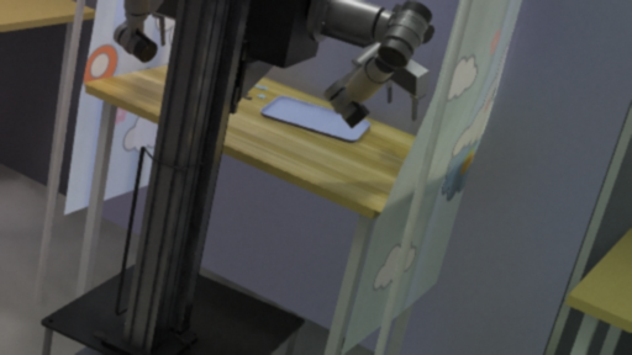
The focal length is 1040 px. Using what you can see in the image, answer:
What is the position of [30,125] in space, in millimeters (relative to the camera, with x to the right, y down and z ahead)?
(-1081, -198, 3921)

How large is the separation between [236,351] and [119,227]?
4.320ft

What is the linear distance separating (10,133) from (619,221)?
2.326 m

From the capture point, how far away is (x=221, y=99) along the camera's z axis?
2293 mm

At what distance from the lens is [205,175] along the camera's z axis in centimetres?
236.4

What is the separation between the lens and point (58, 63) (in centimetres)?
377.4

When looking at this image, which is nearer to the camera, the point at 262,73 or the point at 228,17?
the point at 228,17

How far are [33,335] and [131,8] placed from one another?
3.379ft

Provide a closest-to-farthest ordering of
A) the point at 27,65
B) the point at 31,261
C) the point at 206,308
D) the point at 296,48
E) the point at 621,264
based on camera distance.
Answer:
1. the point at 296,48
2. the point at 621,264
3. the point at 206,308
4. the point at 31,261
5. the point at 27,65

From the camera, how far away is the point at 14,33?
12.644 ft

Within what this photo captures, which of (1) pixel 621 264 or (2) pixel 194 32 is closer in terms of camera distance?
(2) pixel 194 32

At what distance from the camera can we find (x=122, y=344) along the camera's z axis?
8.145 ft

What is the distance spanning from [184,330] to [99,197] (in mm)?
691

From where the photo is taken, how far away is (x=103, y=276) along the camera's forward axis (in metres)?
3.424

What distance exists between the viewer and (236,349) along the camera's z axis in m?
2.596

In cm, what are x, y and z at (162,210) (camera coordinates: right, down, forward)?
(-34.7, 7.4, 234.1)

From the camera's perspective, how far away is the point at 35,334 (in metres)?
3.037
